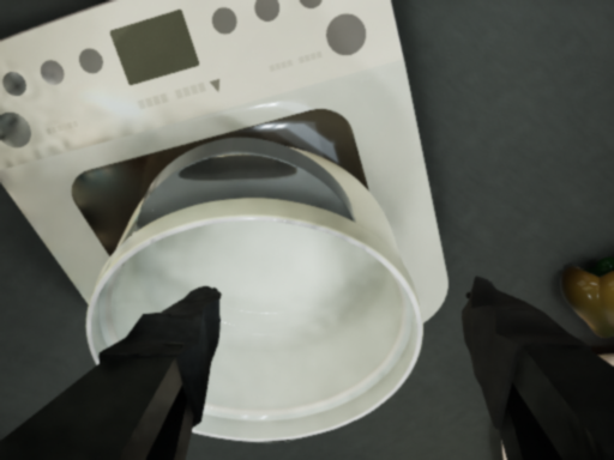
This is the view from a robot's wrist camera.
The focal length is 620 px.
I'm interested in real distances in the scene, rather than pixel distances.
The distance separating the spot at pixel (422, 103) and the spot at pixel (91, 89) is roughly 0.131 m.
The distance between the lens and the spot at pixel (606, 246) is 0.311 m.
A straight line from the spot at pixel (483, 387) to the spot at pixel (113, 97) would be 0.162 m long.
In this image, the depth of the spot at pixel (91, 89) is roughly 0.221 m.
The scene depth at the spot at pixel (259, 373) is 0.267 m.
